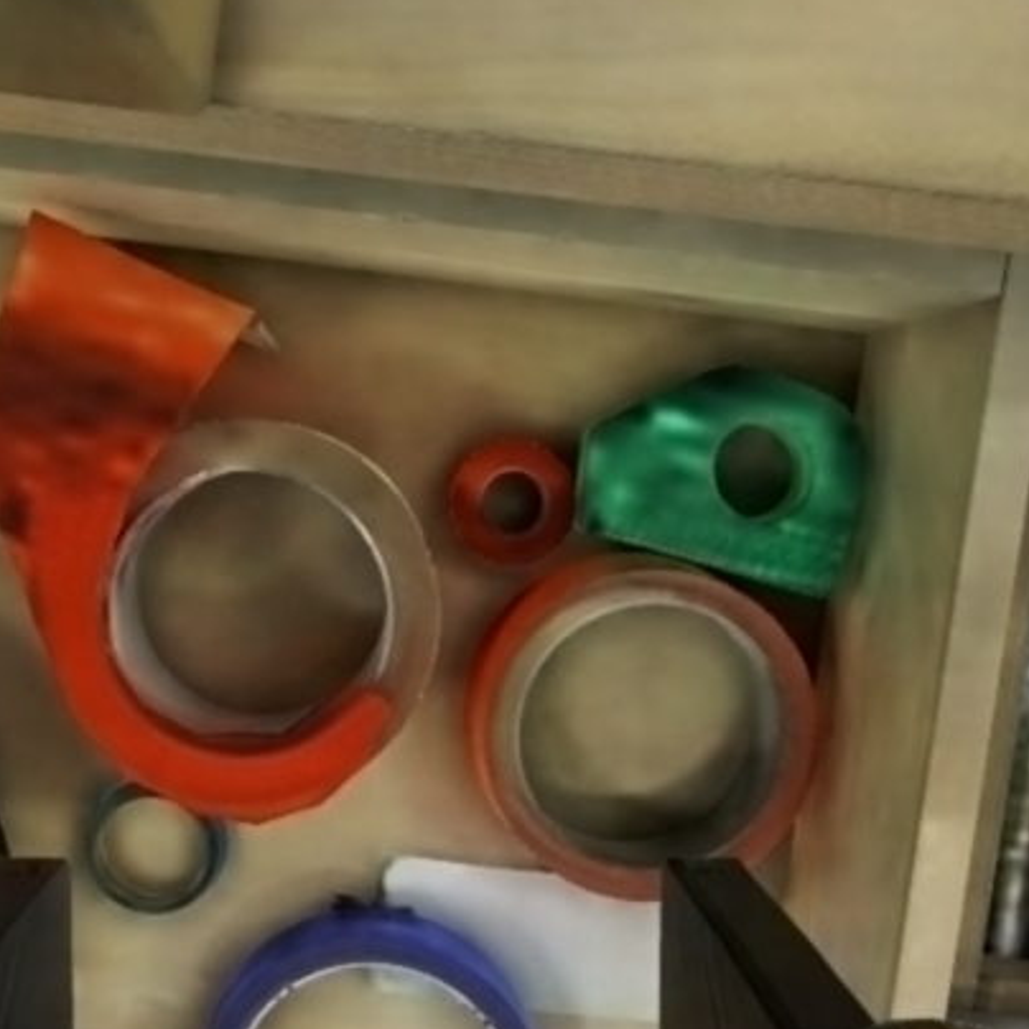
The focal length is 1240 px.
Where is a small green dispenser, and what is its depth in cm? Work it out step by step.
Location: (660, 467)
Opposite edges: (591, 427), (857, 503)
Span in the image = sqrt((857 - 591)^2 + (503 - 427)^2) = 277 px
Actual span: about 7.2 cm
Depth = focal length * actual span / span in the image = 1240 * 7.2 / 277 = 32.2 cm
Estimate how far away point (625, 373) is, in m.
0.342
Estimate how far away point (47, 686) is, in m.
0.349
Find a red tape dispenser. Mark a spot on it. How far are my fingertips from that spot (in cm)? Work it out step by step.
Where the fingertips would meet: pixel (373, 945), depth: about 12.0 cm
Red tape dispenser: pixel (59, 515), depth: about 29.0 cm
Forward = object depth - fingertip depth = 29.0 - 12.0 = 17.0 cm
Right of the fingertips: about -8.0 cm
Down from the fingertips: about -4.7 cm
Distance = sqrt(forward^2 + right^2 + down^2) = sqrt(17.0^2 + (-8.0)^2 + (-4.7)^2) = 19.4 cm
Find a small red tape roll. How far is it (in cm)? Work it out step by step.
Location: (505, 548)
Opposite edges: (451, 503), (574, 503)
Span in the image = 574 - 451 = 123 px
Actual span: about 3.3 cm
Depth = focal length * actual span / span in the image = 1240 * 3.3 / 123 = 33.3 cm
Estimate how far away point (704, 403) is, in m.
0.318
